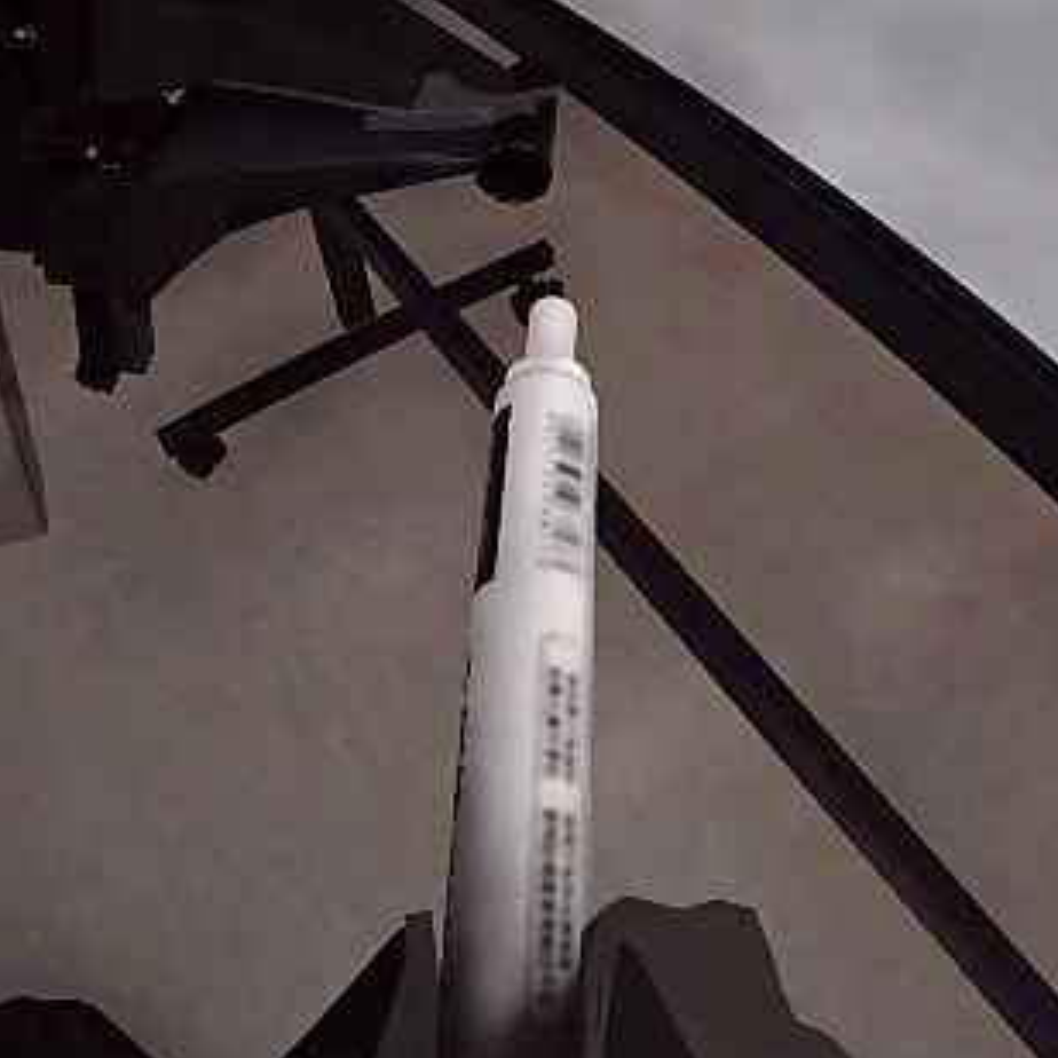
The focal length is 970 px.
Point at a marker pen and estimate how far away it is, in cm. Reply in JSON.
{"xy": [513, 805], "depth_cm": 9.8}
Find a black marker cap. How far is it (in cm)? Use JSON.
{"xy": [527, 159], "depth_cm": 18.5}
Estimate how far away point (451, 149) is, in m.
0.18
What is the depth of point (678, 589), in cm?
63.1
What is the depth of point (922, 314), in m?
0.29
